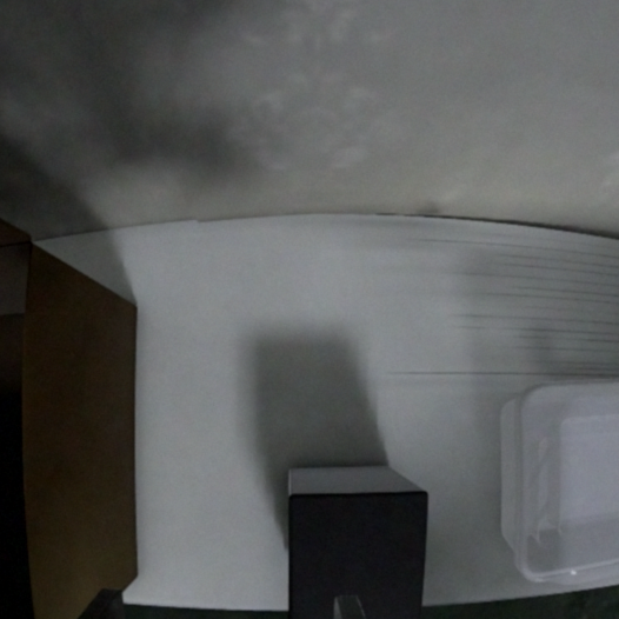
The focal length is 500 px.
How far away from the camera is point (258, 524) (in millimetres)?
389

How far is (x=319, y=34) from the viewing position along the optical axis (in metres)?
0.213

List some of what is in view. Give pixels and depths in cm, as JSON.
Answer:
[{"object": "black box", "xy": [381, 532], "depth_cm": 27.6}]

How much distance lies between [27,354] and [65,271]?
67 millimetres

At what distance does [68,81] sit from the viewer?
221 millimetres

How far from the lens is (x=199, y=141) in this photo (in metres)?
0.300

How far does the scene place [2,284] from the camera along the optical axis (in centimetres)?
30.6

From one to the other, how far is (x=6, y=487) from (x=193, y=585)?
0.657ft

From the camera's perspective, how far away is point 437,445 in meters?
0.407

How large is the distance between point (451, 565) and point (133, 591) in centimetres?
28.9

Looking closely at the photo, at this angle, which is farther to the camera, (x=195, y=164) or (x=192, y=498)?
(x=192, y=498)

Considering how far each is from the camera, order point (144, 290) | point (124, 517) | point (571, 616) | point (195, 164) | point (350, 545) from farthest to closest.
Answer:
point (571, 616) → point (144, 290) → point (124, 517) → point (195, 164) → point (350, 545)

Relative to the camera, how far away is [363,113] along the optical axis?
0.930 feet

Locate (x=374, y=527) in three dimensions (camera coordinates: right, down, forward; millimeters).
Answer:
(41, 128, 276)

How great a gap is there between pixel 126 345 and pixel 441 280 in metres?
0.273

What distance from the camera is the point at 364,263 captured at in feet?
1.422

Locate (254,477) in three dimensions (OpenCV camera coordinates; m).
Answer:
(-0.045, 0.139, 0.396)
